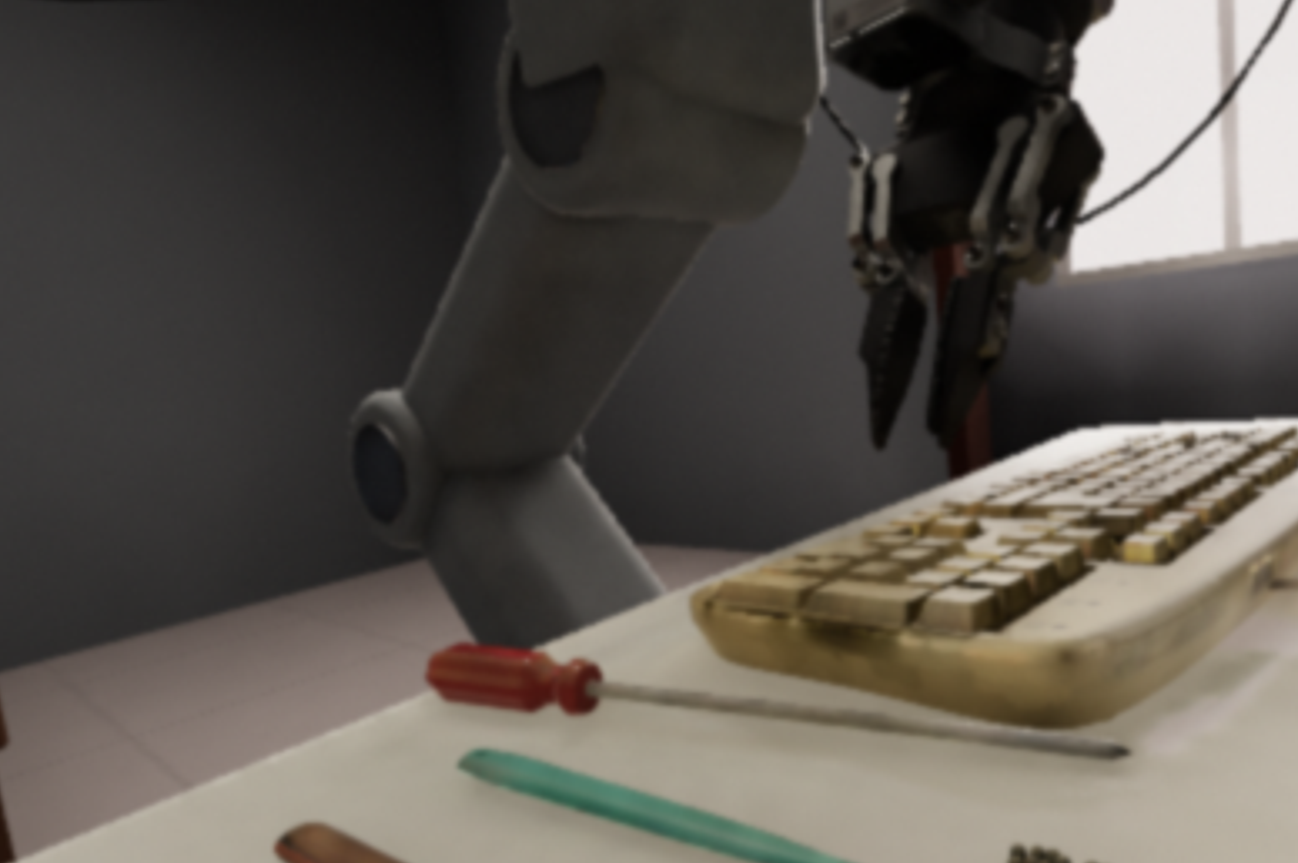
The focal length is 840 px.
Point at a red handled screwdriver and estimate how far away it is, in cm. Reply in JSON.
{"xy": [490, 677], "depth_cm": 25.3}
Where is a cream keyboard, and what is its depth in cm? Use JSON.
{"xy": [1018, 610], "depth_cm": 23.1}
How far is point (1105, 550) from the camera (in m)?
0.280
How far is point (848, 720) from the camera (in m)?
0.212
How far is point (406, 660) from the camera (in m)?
2.024
